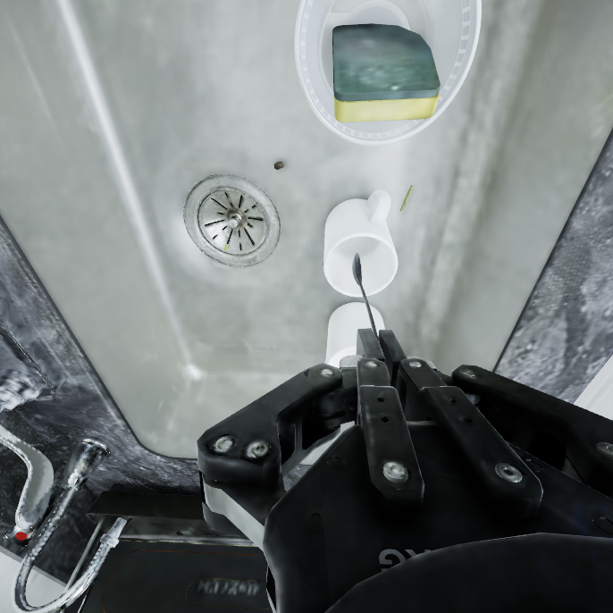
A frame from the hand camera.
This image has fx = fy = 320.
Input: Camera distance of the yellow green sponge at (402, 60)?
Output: 22.9cm
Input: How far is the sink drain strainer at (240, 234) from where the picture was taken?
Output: 40.6cm
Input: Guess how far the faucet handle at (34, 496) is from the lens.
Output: 30.5cm
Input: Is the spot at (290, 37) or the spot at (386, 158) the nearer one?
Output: the spot at (290, 37)
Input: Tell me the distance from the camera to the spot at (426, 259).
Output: 38.0cm
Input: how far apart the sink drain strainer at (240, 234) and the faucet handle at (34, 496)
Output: 33.6cm
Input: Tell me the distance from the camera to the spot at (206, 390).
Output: 51.0cm
